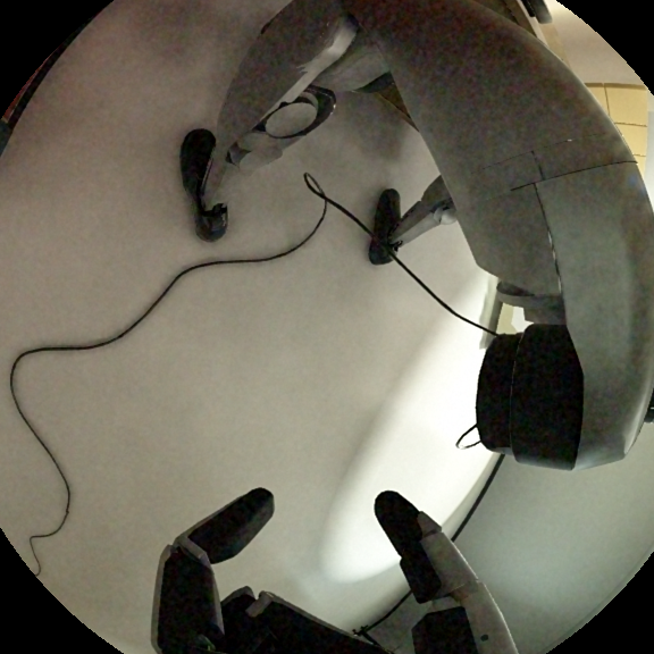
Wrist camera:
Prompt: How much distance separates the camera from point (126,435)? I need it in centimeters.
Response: Somewhere near 39.5 cm.

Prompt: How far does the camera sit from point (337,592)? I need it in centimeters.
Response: It's about 114.9 cm away.

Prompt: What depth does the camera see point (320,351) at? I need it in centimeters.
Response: Estimated at 62.4 cm.

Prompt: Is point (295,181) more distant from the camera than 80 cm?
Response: No.

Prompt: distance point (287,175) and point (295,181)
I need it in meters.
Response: Close to 0.021 m.

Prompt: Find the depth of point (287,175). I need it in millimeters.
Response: It's 475 mm away.

